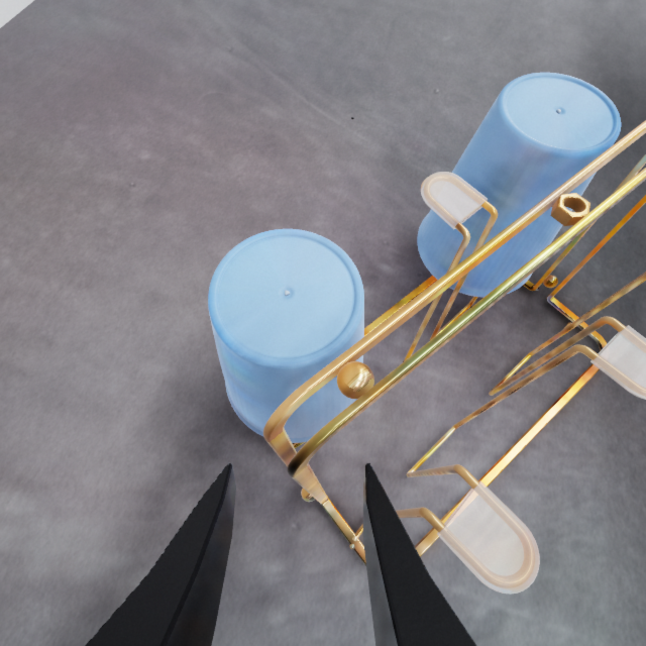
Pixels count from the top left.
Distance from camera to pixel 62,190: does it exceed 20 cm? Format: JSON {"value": true}
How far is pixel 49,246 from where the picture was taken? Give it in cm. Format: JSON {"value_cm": 33.1}
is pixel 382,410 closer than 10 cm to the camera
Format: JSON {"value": false}
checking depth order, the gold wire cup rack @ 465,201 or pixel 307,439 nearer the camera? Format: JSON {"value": "gold wire cup rack @ 465,201"}
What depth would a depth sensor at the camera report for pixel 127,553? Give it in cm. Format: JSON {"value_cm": 23.1}
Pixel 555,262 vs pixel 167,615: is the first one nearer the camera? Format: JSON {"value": false}
